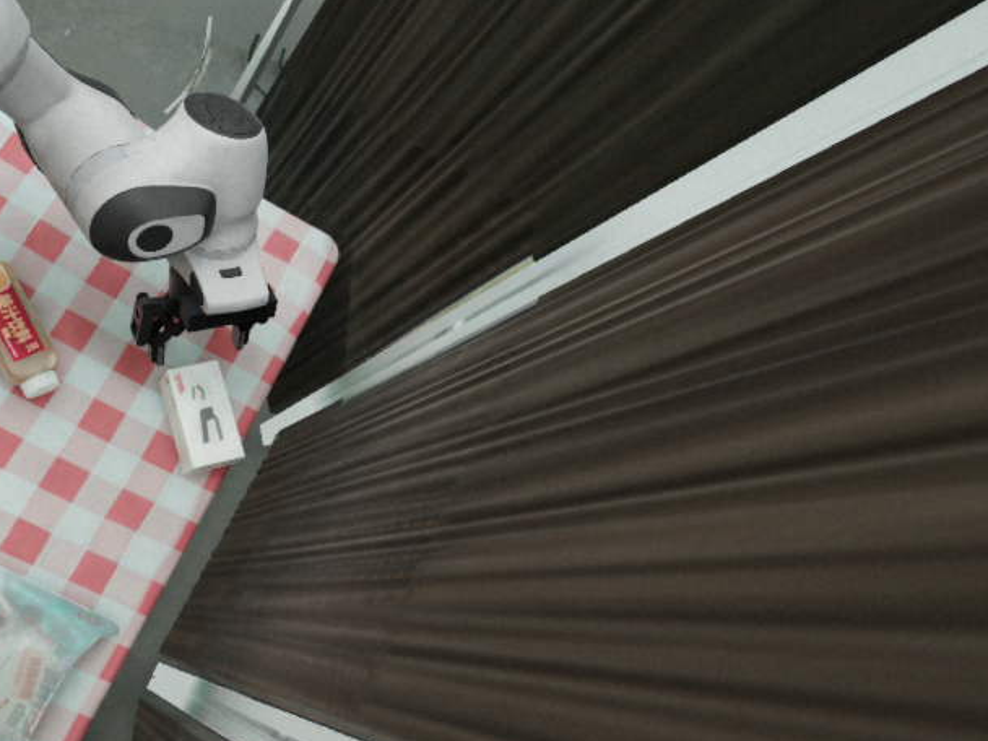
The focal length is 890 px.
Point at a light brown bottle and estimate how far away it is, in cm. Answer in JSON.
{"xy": [23, 342], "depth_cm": 101.4}
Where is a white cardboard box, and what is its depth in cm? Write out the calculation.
Pixel: (194, 400)
Opposite edges: (187, 365), (215, 467)
Size in pixels = √((215 − 187)² + (467 − 365)²) = 106 px
Physical size ≈ 12.8 cm
Depth = focal length × physical size ÷ size in pixels = 890 × 12.8 ÷ 106 = 107.5 cm
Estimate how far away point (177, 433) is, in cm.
108.3
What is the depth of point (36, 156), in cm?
78.7
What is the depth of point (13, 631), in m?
0.944
